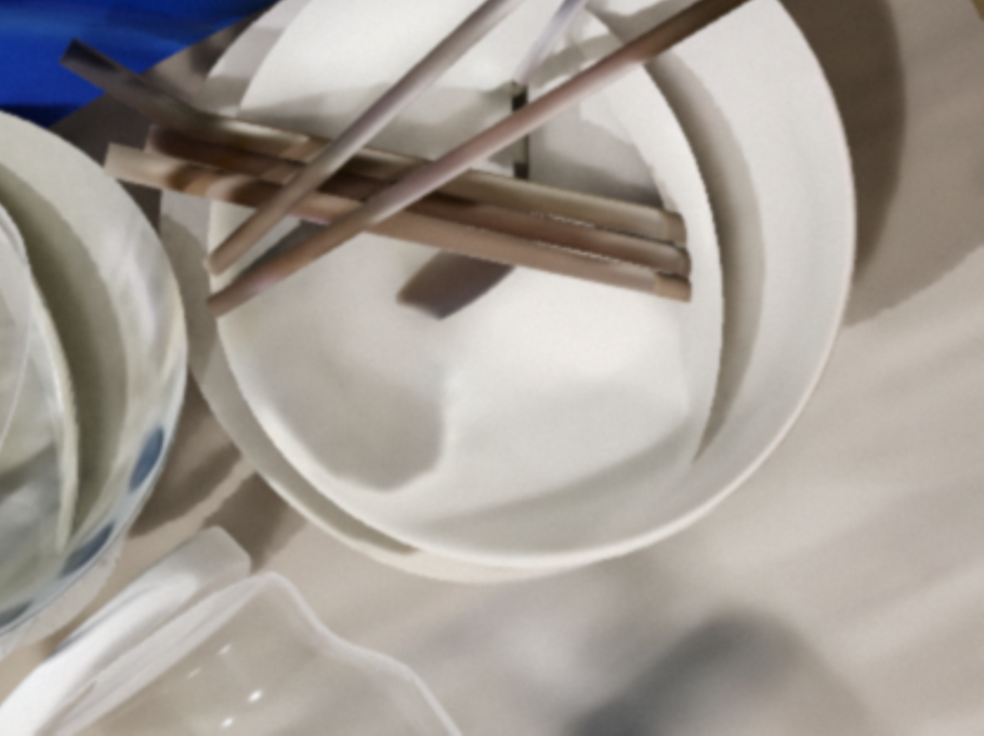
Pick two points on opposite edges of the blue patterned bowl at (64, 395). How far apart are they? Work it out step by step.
Real span ≈ 6.6 cm
Edge pixels: (41, 292), (74, 525)
Span in the image = √((74 − 41)² + (525 − 292)²) = 235 px
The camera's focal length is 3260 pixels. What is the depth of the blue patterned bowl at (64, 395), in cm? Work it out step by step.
Depth = focal length × real span ÷ span in the image = 3260 × 6.6 ÷ 235 = 91.6 cm
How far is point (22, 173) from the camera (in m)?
0.923
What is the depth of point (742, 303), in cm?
88.2
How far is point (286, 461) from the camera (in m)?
0.895
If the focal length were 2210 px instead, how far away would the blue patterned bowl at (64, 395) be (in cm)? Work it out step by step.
Depth = focal length × real span ÷ span in the image = 2210 × 6.6 ÷ 235 = 62.1 cm
